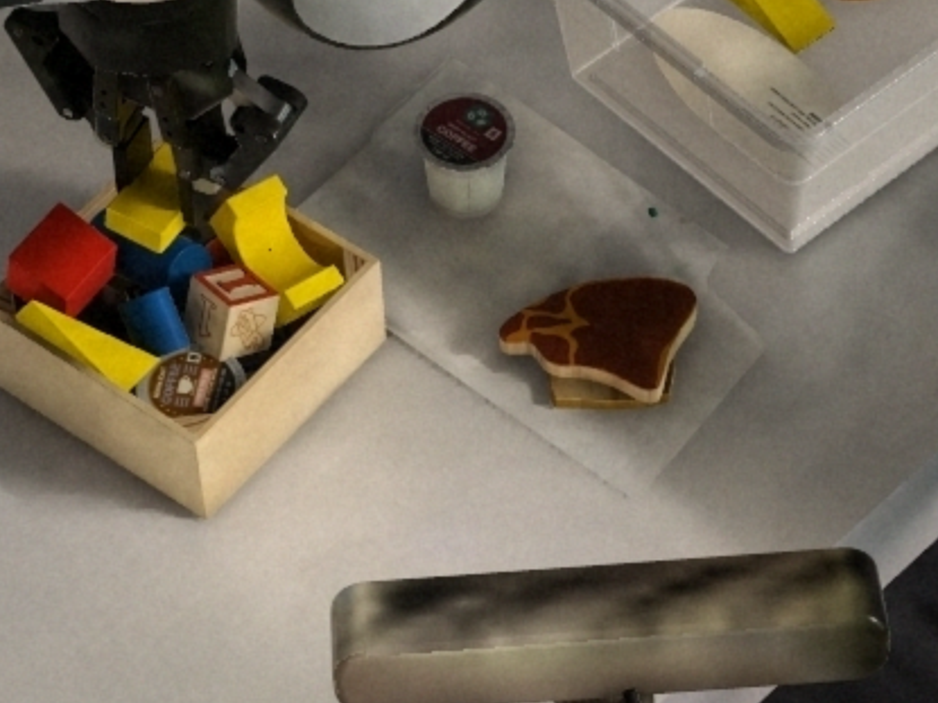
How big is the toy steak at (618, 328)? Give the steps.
Real span ≈ 7.3 cm
Edges: (532, 303), (679, 347)
Span in the image = √((679 − 532)² + (347 − 303)²) = 153 px
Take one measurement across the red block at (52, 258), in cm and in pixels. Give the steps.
Real span ≈ 4.3 cm
Edges: (27, 235), (94, 296)
Span in the image = √((94 − 27)² + (296 − 235)²) = 91 px
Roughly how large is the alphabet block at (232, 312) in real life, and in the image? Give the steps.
Real span ≈ 4.2 cm
Edges: (185, 303), (275, 320)
Span in the image = √((275 − 185)² + (320 − 303)²) = 92 px
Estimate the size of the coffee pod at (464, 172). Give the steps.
Real span ≈ 6.1 cm
Edges: (464, 93), (464, 219)
Span in the image = 219 − 93 = 126 px
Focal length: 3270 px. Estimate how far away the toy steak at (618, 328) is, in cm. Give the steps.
Depth = focal length × real span / span in the image = 3270 × 7.3 / 153 = 156.0 cm
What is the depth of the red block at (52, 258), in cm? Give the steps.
Depth = focal length × real span / span in the image = 3270 × 4.3 / 91 = 154.5 cm
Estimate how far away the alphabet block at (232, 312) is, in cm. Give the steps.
Depth = focal length × real span / span in the image = 3270 × 4.2 / 92 = 149.3 cm
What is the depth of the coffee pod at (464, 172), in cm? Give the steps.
Depth = focal length × real span / span in the image = 3270 × 6.1 / 126 = 158.3 cm
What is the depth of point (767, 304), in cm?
156.9
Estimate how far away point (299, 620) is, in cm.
146.9
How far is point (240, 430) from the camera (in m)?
1.481
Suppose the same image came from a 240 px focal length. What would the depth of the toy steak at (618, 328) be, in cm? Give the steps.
Depth = focal length × real span / span in the image = 240 × 7.3 / 153 = 11.5 cm
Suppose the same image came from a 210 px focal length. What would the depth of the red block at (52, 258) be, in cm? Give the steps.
Depth = focal length × real span / span in the image = 210 × 4.3 / 91 = 9.9 cm
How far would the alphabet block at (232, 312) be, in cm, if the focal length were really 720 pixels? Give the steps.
Depth = focal length × real span / span in the image = 720 × 4.2 / 92 = 32.9 cm
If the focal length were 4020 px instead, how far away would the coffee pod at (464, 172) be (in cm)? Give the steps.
Depth = focal length × real span / span in the image = 4020 × 6.1 / 126 = 194.6 cm
